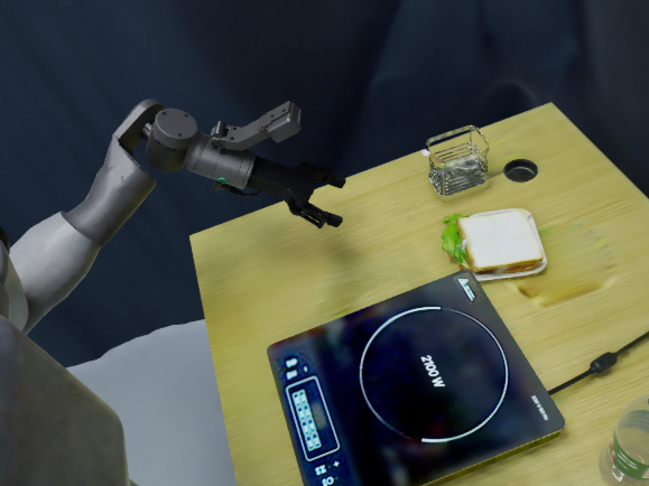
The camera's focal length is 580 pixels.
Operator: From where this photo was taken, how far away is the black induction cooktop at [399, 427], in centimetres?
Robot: about 78.2 cm
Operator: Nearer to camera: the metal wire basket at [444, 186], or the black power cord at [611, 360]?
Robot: the black power cord
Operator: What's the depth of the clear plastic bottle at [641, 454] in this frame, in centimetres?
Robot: about 61.8 cm
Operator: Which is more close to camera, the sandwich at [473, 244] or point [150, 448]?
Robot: the sandwich at [473, 244]
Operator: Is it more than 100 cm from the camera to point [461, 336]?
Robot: no
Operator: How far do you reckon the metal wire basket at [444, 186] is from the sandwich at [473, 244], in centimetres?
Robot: about 14.8 cm
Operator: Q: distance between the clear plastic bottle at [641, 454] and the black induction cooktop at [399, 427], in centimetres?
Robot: about 29.1 cm
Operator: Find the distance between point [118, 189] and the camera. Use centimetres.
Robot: about 76.1 cm
